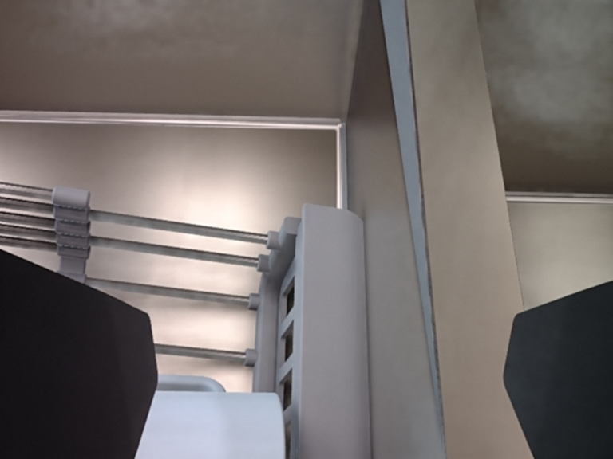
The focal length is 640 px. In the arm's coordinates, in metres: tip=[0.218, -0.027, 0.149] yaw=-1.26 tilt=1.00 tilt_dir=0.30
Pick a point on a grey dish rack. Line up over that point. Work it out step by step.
Grey dish rack: at (315, 406)
Where the gripper would land: below the picture
Offset right in the picture ≈ 0.005 m
Offset up in the picture ≈ 0.039 m
Picture right, in the arm's axes = (cos(yaw), sin(yaw)) = (cos(-1.26), sin(-1.26)) = (0.306, -0.952)
Picture up, in the arm's axes = (-sin(yaw), cos(yaw)) = (0.952, 0.306)
Move = offset right · picture right + offset up · picture up = 0.005 · (0.306, -0.952) + 0.039 · (0.952, 0.306) = (0.039, 0.007) m
New position = tip + move = (0.218, -0.027) + (0.039, 0.007) = (0.257, -0.020) m
Distance to move = √(0.039² + 0.007²) = 0.040 m
Lined up to begin with (within 0.02 m)? 0.040 ≥ 0.02, so no
